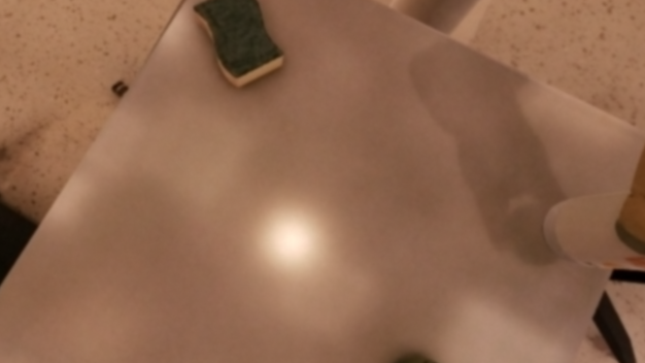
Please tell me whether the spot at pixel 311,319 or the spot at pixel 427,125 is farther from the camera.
spot at pixel 427,125
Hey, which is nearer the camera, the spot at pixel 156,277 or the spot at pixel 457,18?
spot at pixel 156,277
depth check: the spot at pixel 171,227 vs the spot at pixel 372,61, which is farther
spot at pixel 372,61
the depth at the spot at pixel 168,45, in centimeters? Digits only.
42.6
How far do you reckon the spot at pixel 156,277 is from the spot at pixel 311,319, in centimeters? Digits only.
18.4
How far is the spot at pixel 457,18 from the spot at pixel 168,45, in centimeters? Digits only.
68.9
